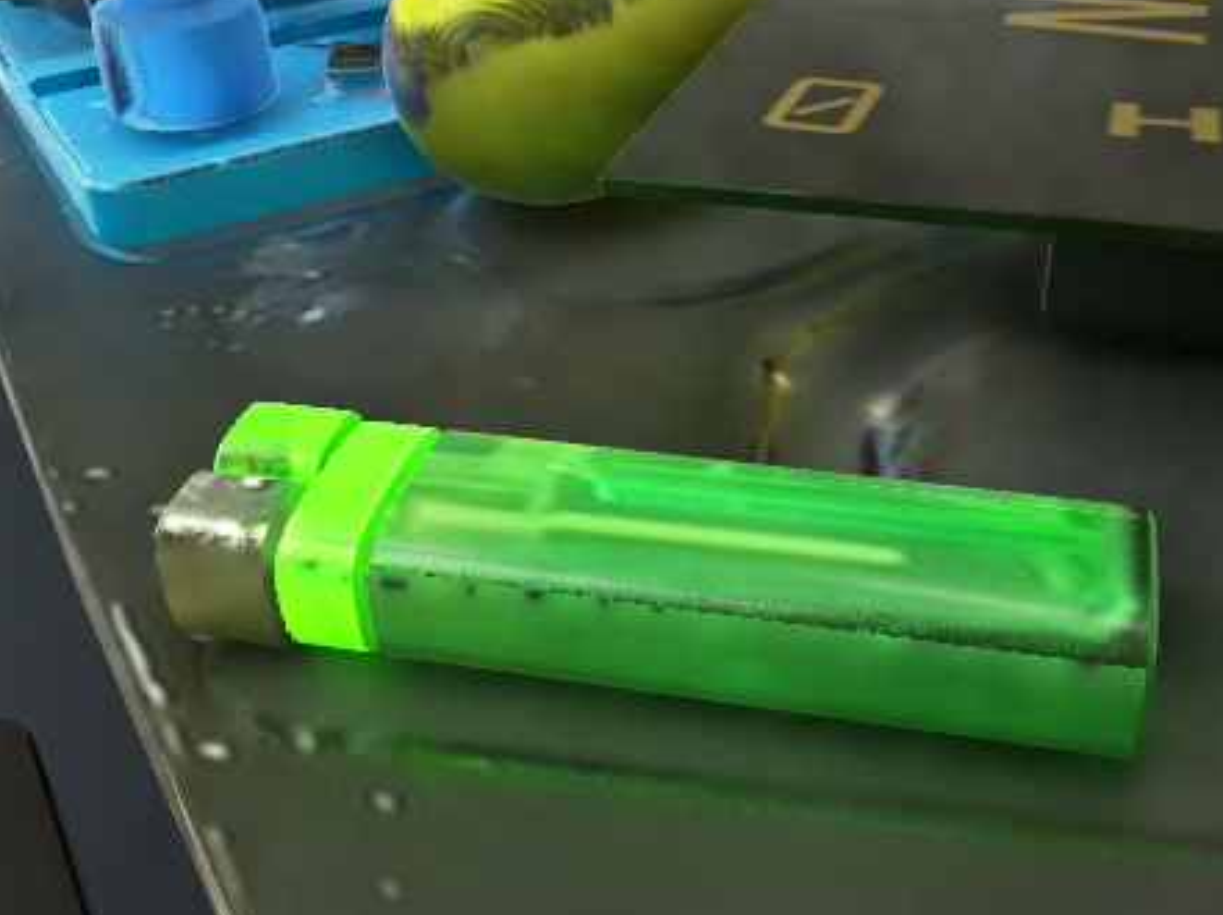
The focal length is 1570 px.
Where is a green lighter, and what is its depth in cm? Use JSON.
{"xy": [752, 583], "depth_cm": 12.5}
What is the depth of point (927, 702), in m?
0.124
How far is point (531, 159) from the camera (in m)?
0.193
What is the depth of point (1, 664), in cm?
130.3
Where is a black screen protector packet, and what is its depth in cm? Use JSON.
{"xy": [1049, 84], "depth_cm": 15.5}
